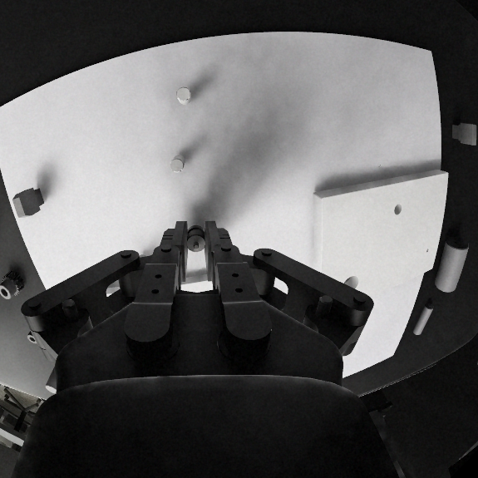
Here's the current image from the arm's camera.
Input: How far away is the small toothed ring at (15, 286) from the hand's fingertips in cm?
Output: 17.9 centimeters.
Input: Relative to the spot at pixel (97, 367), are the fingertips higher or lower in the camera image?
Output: Higher.
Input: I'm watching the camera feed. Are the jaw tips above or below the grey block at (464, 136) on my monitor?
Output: Below.
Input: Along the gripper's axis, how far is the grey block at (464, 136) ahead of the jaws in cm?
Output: 0.5 centimeters.
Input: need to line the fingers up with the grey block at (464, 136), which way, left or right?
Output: Right.
